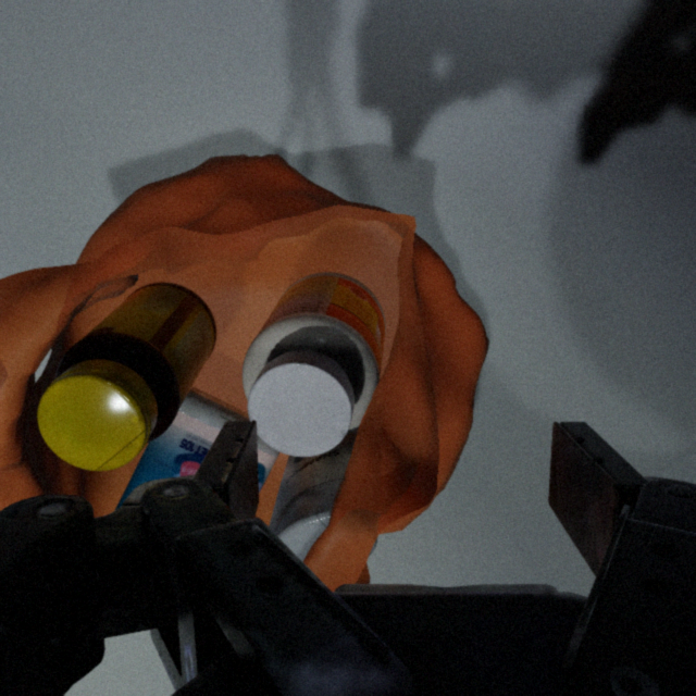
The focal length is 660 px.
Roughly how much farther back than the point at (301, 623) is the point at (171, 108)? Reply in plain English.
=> Approximately 23.7 cm.
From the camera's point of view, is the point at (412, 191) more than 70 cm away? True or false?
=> false
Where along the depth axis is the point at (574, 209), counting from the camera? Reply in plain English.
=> The point at (574, 209) sits about 30.9 cm away.
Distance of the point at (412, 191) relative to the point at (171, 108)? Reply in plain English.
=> Somewhere around 11.8 cm.
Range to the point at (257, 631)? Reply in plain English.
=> That's 6.8 cm.
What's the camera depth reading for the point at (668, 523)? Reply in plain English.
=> Depth: 9.9 cm.
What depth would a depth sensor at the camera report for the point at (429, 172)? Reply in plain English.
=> It's roughly 30.8 cm from the lens.
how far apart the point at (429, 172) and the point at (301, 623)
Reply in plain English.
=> Around 26.7 cm, point to point.
